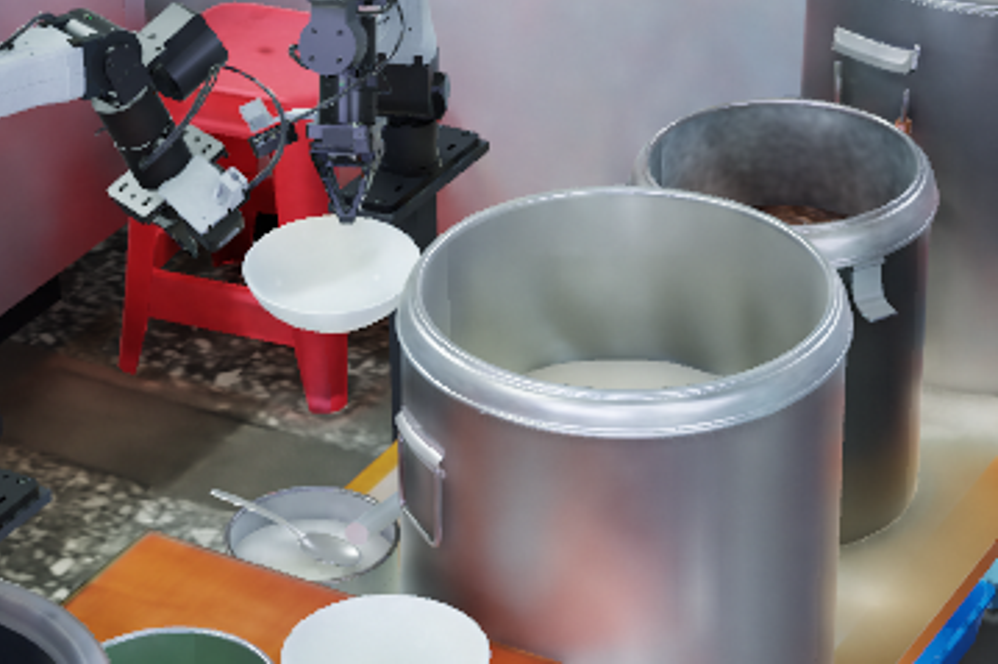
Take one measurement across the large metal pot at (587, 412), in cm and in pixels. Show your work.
Actual span ≈ 37.6 cm
Opposite edges: (398, 425), (842, 425)
Span in pixels = 842 - 398 = 444 px
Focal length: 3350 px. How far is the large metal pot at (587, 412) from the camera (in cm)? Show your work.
Distance = focal length * actual span / span in pixels = 3350 * 37.6 / 444 = 283.7 cm
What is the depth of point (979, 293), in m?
3.38
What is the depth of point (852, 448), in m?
3.15
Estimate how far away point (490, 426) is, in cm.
277.5
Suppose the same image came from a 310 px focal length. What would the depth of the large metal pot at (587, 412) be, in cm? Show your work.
Distance = focal length * actual span / span in pixels = 310 * 37.6 / 444 = 26.3 cm
